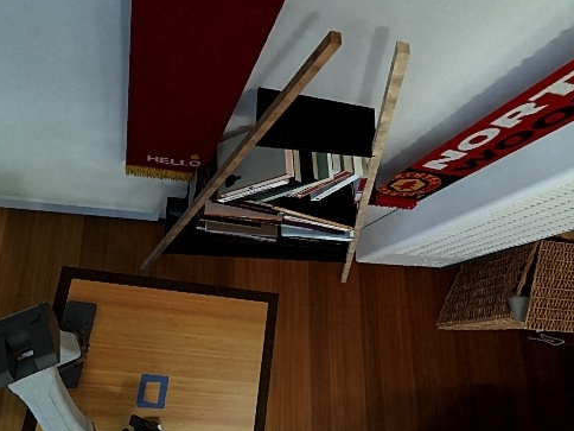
The camera is separated from the book at column 223, row 211 by 1.23 meters.
From the lens, the surface at column 163, row 195 is about 1.56 meters away.
The surface at column 145, row 4 is at a depth of 0.63 meters.
